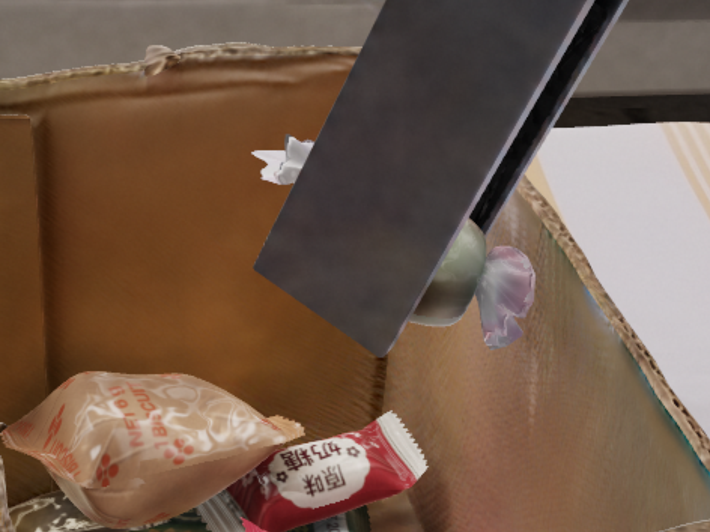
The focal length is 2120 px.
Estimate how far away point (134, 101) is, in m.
0.598
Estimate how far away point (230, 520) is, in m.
0.608
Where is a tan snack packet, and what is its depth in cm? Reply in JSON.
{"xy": [112, 424], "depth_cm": 57.7}
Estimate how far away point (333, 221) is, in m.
0.301
